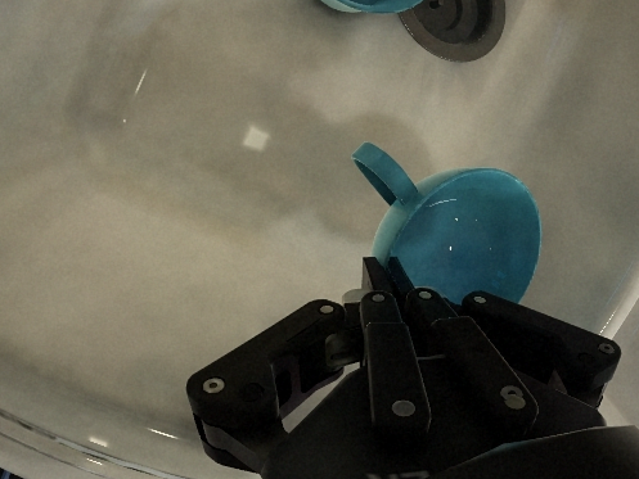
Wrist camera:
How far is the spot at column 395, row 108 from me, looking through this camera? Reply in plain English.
I'd estimate 288mm.

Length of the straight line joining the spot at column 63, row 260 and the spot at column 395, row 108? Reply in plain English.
My estimate is 256mm.

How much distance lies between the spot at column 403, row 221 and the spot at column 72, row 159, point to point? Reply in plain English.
Around 219mm, point to point.

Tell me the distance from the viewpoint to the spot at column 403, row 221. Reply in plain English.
153mm or so.

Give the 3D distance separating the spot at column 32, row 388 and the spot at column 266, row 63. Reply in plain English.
approx 249mm

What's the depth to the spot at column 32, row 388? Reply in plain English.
Close to 99mm.

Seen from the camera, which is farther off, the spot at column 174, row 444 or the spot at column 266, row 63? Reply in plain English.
Looks like the spot at column 266, row 63.

